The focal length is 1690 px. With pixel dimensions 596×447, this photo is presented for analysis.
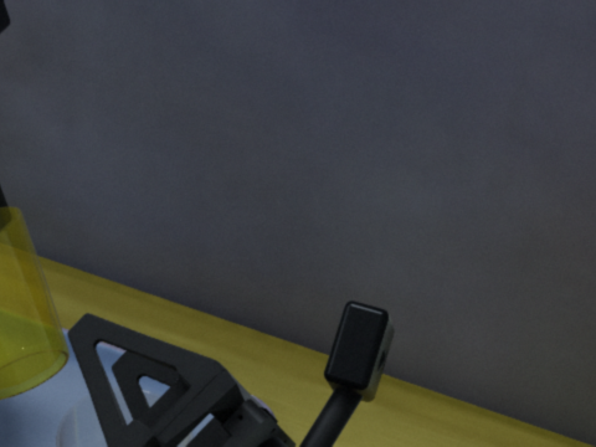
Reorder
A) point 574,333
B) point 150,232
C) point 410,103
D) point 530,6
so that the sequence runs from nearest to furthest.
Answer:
point 530,6 < point 410,103 < point 574,333 < point 150,232

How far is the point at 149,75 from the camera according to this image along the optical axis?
1.09 meters

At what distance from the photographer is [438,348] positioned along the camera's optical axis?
1.16 metres

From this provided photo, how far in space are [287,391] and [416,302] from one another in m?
0.11

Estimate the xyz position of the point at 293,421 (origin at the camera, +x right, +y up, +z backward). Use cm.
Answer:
(-0.3, -13.5, -115.3)

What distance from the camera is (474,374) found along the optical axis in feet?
3.82

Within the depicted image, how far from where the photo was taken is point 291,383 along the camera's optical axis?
1179 mm

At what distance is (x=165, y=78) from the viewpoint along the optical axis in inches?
42.93

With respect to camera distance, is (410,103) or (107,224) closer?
(410,103)

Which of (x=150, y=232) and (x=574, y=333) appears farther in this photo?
(x=150, y=232)

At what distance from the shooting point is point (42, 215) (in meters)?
1.22

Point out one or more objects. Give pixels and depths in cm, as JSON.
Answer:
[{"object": "yellow glass cup", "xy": [0, 337], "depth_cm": 94.6}]

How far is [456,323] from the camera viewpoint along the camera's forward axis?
1139 millimetres

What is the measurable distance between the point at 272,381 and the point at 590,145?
0.990 ft

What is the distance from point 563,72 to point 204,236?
0.31 meters

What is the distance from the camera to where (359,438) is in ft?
3.77

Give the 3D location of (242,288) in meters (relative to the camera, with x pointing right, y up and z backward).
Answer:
(-0.039, -0.046, -1.192)

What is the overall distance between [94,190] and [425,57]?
28.9cm
